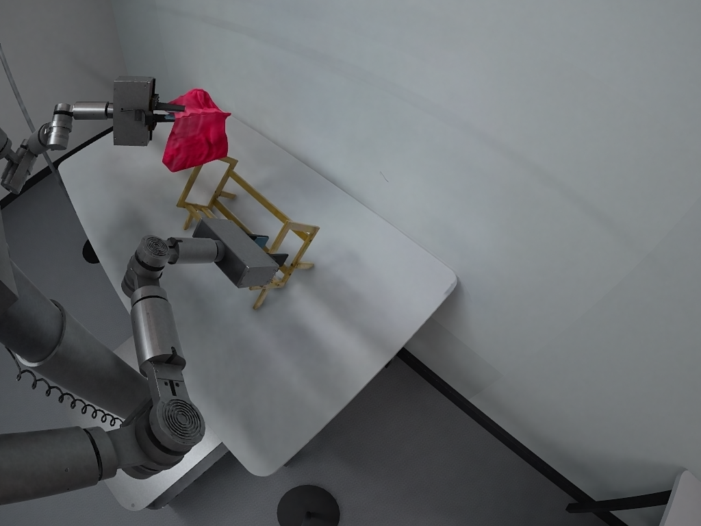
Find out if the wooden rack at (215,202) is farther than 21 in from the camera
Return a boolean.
True
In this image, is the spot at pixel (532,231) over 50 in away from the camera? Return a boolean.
False
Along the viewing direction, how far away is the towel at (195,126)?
Approximately 26.9 in
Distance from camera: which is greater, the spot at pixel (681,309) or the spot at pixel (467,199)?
The spot at pixel (467,199)
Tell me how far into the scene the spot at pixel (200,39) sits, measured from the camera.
Approximately 50.3 in
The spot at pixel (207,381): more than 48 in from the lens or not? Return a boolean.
False
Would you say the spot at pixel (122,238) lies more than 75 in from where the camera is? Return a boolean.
False
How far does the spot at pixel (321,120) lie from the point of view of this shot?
Approximately 42.9 in
